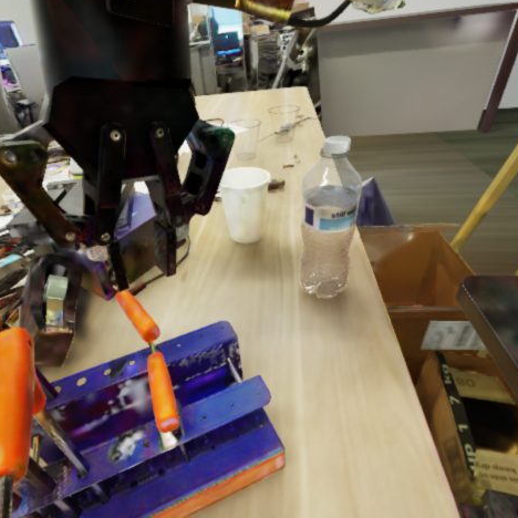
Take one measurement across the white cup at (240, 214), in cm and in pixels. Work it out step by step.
Real span ~ 12.9 cm
Opposite edges: (237, 241), (246, 167)
Span in the image = sqrt((246 - 237)**2 + (241 - 167)**2) = 75 px
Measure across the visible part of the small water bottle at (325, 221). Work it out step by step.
Real span ~ 5.8 cm
Opposite edges: (302, 221), (355, 223)
Span in the image = sqrt((355 - 302)**2 + (223 - 221)**2) = 53 px
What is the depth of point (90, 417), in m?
0.271
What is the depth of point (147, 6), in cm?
12.7
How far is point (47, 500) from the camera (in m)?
0.198
